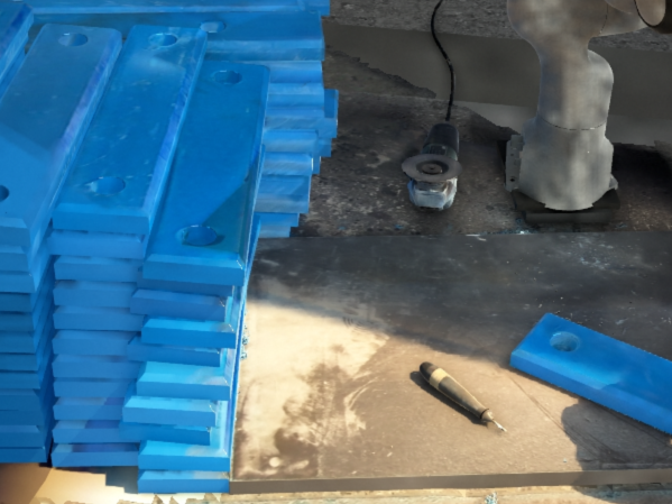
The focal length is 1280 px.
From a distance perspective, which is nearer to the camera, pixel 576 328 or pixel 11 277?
pixel 11 277

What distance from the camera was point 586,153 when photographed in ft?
6.630

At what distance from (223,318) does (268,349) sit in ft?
0.888

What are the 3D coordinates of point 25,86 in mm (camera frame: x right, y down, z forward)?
(-397, -210, 1636)

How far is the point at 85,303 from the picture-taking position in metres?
1.519

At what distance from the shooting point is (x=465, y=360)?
1.761m

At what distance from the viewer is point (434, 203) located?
2.030 meters

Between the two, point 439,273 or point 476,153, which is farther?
point 476,153

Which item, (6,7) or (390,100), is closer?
(6,7)

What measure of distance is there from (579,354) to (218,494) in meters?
0.522

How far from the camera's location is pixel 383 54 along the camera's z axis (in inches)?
100.34

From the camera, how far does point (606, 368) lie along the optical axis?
170.7 centimetres

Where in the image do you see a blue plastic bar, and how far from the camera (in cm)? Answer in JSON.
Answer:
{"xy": [671, 395], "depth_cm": 166.7}

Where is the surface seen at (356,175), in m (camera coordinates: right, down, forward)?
(0.034, -0.130, 2.181)

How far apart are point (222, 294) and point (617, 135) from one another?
1.065 meters

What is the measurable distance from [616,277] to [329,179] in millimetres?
523

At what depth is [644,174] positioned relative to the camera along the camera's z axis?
220.8cm

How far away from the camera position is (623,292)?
1896mm
